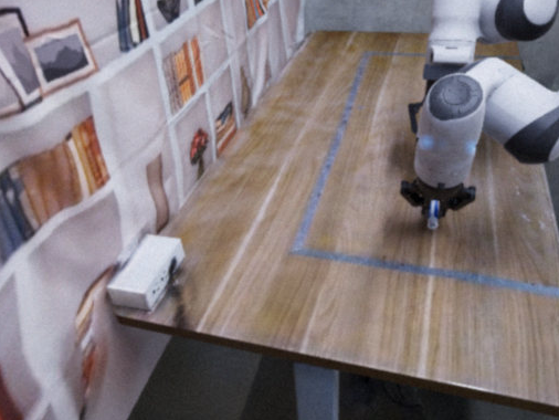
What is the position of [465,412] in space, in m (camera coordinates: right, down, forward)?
(0.584, 0.636, 1.582)

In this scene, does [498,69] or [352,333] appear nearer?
[498,69]

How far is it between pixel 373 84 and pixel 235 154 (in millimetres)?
535

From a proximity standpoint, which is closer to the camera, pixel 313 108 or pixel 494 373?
pixel 494 373

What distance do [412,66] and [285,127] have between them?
54.5cm

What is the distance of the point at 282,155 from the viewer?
3.996ft

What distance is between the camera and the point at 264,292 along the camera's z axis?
0.859 metres

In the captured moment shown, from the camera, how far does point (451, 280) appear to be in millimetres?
854

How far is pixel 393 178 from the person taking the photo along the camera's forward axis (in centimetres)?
110.8

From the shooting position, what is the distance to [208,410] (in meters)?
1.646

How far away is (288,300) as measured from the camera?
842 millimetres

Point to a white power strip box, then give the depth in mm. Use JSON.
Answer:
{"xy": [148, 275], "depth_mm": 842}

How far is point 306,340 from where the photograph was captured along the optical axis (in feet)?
2.533

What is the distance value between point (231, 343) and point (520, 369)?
0.423 metres

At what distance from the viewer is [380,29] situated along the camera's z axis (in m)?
1.884

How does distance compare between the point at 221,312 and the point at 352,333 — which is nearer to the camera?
the point at 352,333

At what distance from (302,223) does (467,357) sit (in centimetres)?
40.1

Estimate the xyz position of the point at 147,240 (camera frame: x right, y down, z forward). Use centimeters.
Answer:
(-24.0, 5.5, 91.9)
